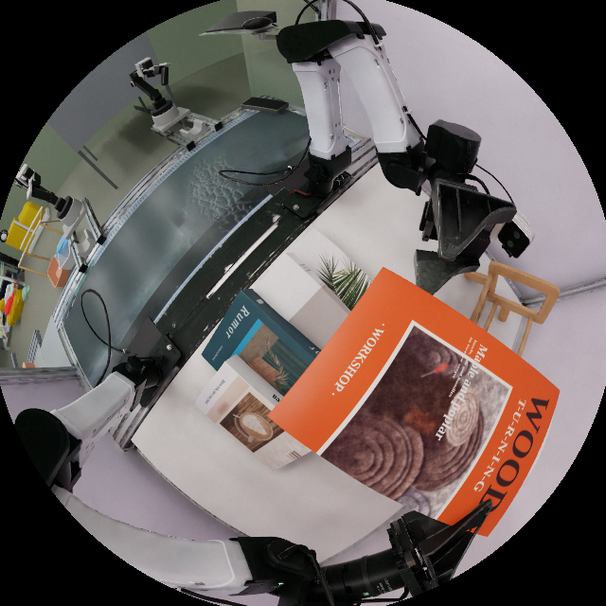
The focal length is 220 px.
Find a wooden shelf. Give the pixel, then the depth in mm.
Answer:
[507,306], 399 mm

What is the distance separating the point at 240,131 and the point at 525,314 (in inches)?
40.04

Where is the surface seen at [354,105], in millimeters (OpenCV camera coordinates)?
(164, -627, 470)

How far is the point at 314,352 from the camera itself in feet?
1.15

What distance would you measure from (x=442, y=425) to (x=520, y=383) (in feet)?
0.33

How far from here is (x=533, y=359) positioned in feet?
1.18

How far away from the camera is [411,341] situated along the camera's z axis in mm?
171

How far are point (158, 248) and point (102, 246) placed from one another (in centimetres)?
27.5

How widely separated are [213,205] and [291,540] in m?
0.96

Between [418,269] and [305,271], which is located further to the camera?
[305,271]

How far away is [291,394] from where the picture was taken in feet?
0.56

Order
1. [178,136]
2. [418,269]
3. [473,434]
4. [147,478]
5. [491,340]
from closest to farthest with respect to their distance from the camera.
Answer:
1. [473,434]
2. [491,340]
3. [418,269]
4. [147,478]
5. [178,136]

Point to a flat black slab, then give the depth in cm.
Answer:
(272, 104), 55.1 cm

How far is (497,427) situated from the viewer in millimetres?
116

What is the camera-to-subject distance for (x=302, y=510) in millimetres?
370

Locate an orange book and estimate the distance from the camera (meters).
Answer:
(411,397), 0.151 meters

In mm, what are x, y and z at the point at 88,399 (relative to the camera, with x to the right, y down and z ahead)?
(-294, 132, 170)

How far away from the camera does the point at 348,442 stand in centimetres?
14.4

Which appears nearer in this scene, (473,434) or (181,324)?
(473,434)

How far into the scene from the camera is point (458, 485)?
0.337ft
